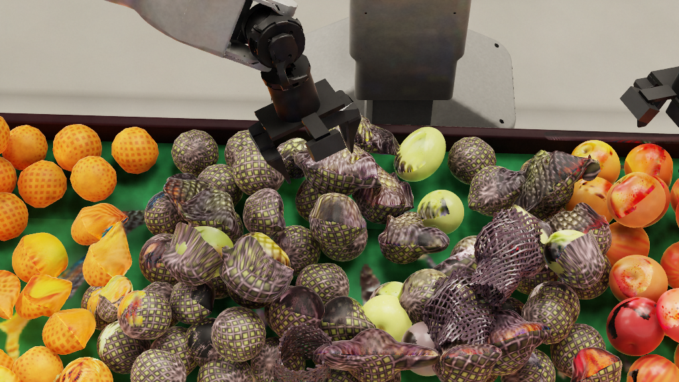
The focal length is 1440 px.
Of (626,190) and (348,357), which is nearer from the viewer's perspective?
(348,357)

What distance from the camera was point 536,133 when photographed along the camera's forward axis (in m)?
2.174

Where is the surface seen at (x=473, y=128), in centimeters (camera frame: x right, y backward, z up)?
(20.3, -217.7, 9.4)

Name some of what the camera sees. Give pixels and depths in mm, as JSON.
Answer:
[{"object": "netted fruit", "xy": [336, 230], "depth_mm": 1973}, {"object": "red apple", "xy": [630, 325], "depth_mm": 1928}, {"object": "dark net sleeve", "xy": [445, 335], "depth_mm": 1852}, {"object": "orange apple", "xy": [630, 200], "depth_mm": 1996}, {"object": "green apple", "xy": [422, 144], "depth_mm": 2106}]

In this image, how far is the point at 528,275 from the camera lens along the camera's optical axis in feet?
6.389

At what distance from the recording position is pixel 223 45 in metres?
1.736

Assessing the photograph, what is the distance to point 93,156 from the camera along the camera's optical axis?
2119mm

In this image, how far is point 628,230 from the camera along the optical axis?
2.052 meters

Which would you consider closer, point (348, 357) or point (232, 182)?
point (348, 357)

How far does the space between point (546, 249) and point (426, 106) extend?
2.022 ft

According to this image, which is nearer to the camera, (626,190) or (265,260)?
(265,260)

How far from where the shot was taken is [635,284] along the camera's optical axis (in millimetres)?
1984

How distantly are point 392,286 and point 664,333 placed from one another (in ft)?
1.226

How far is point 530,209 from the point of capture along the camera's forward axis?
6.636 ft

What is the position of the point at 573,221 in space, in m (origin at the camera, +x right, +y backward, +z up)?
(0.321, -1.976, -0.041)

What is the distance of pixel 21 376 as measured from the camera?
1.934 metres

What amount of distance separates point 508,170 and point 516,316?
0.936ft

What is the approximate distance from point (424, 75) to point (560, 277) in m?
0.561
